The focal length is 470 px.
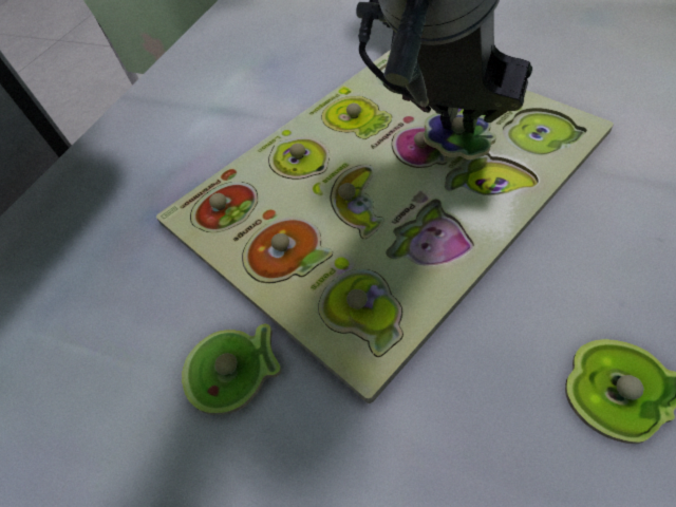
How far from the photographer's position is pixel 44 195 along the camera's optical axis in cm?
42.0

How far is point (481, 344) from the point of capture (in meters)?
0.282

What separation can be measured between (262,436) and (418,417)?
0.088 meters

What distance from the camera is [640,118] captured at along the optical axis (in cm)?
38.0

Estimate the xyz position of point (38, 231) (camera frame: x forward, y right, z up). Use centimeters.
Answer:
(39.4, -24.0, 1.7)

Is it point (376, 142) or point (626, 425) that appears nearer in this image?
point (626, 425)

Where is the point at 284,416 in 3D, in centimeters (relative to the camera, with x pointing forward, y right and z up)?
(27.4, -3.0, -9.4)

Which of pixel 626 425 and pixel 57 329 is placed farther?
pixel 57 329

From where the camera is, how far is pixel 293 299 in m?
0.311

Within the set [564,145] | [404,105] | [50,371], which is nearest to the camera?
[50,371]

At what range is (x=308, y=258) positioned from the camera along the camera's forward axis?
1.083 ft

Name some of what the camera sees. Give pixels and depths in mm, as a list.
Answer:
- fruit puzzle board [423, 260]: 320 mm

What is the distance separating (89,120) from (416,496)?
1935 millimetres

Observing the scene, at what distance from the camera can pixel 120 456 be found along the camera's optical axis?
0.899 ft

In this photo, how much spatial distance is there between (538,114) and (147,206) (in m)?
0.335

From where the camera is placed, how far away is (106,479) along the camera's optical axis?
0.268 meters

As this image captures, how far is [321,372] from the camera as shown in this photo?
28.7 centimetres

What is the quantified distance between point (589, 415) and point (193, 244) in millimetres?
278
